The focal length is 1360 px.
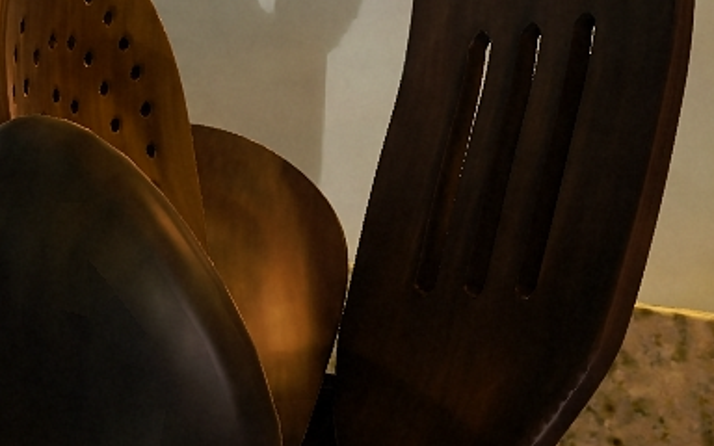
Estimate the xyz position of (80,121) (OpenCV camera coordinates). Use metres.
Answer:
(-0.049, -0.018, 0.241)

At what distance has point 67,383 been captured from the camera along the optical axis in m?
0.157

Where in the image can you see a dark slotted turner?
[514,277]

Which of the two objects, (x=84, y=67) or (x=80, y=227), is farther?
(x=84, y=67)

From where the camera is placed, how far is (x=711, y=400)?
753 millimetres

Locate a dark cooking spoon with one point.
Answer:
[183, 439]

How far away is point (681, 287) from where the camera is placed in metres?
0.773

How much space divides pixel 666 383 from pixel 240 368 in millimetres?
640

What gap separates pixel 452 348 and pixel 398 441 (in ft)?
0.065

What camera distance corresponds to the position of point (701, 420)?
75.7cm

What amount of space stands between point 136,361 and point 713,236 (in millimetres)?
648

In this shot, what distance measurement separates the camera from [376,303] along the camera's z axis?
273 millimetres

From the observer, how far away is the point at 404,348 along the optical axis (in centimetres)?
26.1

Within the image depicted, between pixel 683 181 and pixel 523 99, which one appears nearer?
pixel 523 99

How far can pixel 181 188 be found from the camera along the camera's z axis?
26.6 centimetres

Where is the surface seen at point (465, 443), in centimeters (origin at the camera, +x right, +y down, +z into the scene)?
(1.9, 3.8, 23.6)

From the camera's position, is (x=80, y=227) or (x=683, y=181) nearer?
(x=80, y=227)

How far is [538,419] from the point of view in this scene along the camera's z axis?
0.740ft

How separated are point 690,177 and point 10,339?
2.119 ft
